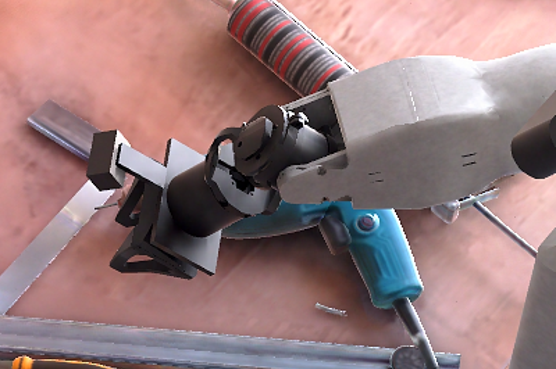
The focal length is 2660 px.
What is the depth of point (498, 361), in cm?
229.4
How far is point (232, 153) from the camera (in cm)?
217.2
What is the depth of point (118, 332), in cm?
230.0
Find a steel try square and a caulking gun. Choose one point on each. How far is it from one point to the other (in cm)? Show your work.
Steel try square: at (54, 236), depth ≈ 235.2 cm
Caulking gun: at (292, 64), depth ≈ 241.1 cm
Gap across the image ≈ 26.2 cm
Depth gap = 241.1 - 235.2 = 5.9 cm
Straight-line distance = √(gap across the image² + depth gap²) = √(26.2² + 5.9²) = 26.9 cm
